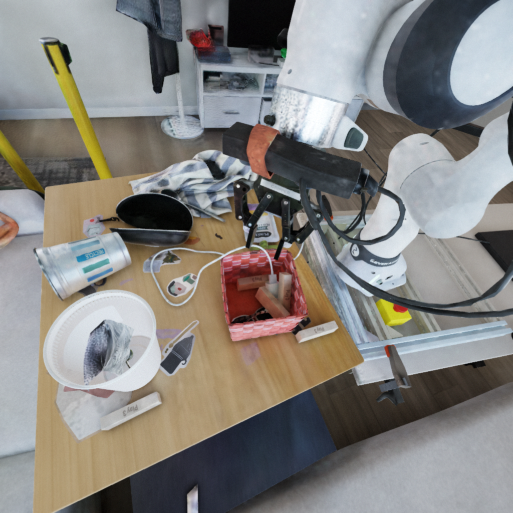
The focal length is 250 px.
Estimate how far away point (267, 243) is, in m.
0.565
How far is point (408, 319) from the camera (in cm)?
72.8
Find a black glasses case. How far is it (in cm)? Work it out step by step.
Pixel: (157, 211)
Opposite edges: (116, 214), (192, 224)
Size in pixels = √((192 − 116)² + (224 − 214)²) = 77 px
Physical size ≈ 16.2 cm
Distance = focal length × physical size ÷ size in pixels = 250 × 16.2 ÷ 77 = 52.6 cm
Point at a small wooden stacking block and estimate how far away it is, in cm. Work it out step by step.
Pixel: (312, 333)
Opposite edges: (296, 337), (337, 325)
Size in pixels = √((337 − 296)² + (337 − 325)²) = 43 px
Physical size ≈ 7.9 cm
Distance = focal length × physical size ÷ size in pixels = 250 × 7.9 ÷ 43 = 45.9 cm
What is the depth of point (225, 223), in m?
0.603
